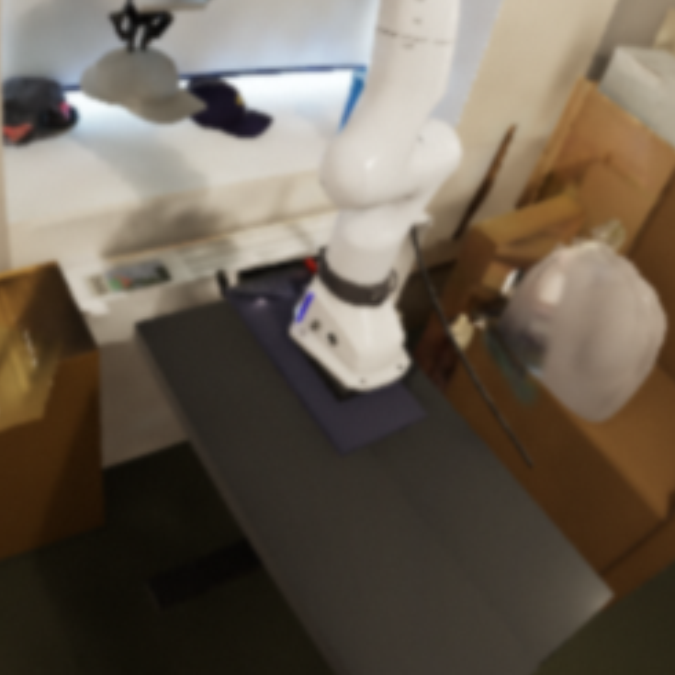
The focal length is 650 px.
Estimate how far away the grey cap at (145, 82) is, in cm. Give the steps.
True size: about 24.3 cm
Edge pixels: (96, 63), (206, 106)
Size in the image = sqrt((206 - 96)^2 + (106 - 63)^2) = 118 px
Distance from the camera = focal length * true size / size in the image = 650 * 24.3 / 118 = 133.9 cm
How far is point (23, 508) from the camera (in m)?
1.330
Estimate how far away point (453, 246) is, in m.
2.203
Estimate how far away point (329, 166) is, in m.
0.845
